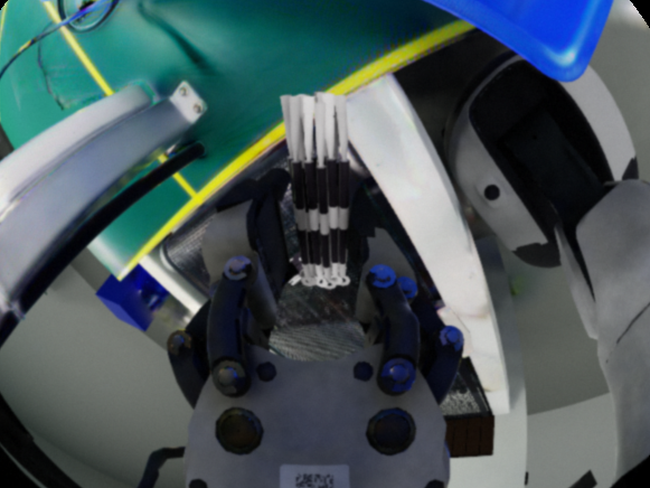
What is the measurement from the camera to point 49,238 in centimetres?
10.9

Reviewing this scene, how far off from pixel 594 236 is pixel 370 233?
356 mm

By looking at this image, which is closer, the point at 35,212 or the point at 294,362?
the point at 294,362

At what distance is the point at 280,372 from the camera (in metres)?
0.066

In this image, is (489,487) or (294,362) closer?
(294,362)

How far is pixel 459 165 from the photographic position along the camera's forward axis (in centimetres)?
67.3

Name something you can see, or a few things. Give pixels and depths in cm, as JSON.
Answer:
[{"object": "grey post", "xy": [56, 175], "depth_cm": 11.7}]

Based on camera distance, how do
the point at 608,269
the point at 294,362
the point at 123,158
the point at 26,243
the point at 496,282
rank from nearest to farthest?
the point at 294,362, the point at 26,243, the point at 123,158, the point at 608,269, the point at 496,282

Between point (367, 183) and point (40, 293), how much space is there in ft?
1.110

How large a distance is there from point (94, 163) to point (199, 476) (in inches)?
8.19

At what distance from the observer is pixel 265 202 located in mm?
91

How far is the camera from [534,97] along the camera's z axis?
539 millimetres

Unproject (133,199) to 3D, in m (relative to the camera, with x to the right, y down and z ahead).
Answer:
(-0.158, -0.036, 0.183)

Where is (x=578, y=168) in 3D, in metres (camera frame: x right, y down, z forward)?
(0.710, -0.207, 0.501)

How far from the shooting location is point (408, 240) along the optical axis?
0.356 m

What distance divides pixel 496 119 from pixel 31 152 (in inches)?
36.58

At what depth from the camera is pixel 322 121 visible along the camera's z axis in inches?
3.81

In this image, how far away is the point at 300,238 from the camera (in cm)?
13.3
